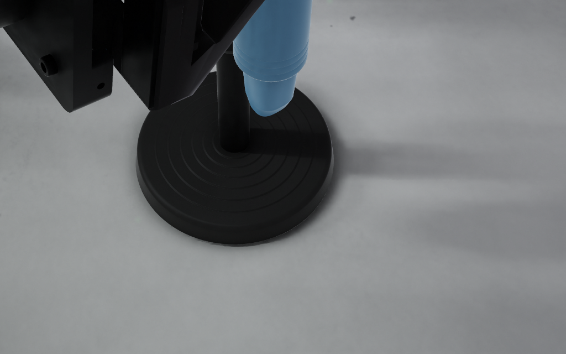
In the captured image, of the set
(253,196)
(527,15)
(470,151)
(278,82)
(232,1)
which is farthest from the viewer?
(527,15)

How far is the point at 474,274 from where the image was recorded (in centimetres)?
57.6

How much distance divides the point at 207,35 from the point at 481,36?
38.1 cm

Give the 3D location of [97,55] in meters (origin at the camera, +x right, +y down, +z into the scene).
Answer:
(-0.051, -0.034, 0.299)

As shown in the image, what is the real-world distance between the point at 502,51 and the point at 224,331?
25.0cm

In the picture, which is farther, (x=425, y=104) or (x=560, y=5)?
(x=560, y=5)

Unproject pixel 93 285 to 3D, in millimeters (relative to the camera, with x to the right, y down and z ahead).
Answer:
(-100, 57, 567)

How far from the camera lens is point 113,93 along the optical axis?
24.97 inches

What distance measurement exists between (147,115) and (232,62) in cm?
10.2

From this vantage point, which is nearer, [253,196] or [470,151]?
[253,196]

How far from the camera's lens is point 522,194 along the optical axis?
0.60 metres

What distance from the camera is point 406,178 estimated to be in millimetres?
608

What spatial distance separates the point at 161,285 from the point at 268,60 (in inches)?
6.75

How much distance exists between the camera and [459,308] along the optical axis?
565 mm

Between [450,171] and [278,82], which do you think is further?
[450,171]

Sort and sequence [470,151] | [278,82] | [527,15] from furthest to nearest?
[527,15]
[470,151]
[278,82]

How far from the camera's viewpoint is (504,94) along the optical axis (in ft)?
2.10

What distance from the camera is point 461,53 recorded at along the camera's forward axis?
0.66m

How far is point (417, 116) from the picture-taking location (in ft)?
2.07

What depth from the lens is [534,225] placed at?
59.3cm

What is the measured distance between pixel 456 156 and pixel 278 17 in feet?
0.73

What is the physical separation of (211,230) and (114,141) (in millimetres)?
88

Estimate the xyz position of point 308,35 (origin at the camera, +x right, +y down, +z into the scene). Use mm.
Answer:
(11, -59, 450)
